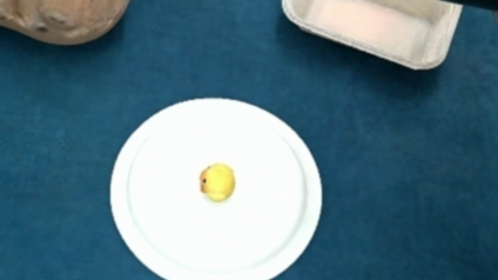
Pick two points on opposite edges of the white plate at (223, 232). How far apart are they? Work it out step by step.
Physical size ≈ 20.4 cm
Edges: (110, 195), (321, 195)
Apparent size = 321 - 110 = 211 px
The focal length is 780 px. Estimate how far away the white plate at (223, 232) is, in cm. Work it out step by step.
Depth = focal length · physical size / apparent size = 780 · 20.4 / 211 = 75.4 cm
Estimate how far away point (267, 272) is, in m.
0.733
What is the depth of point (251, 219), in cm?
73.7
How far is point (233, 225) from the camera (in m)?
0.731
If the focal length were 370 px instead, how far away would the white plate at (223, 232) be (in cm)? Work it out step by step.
Depth = focal length · physical size / apparent size = 370 · 20.4 / 211 = 35.8 cm
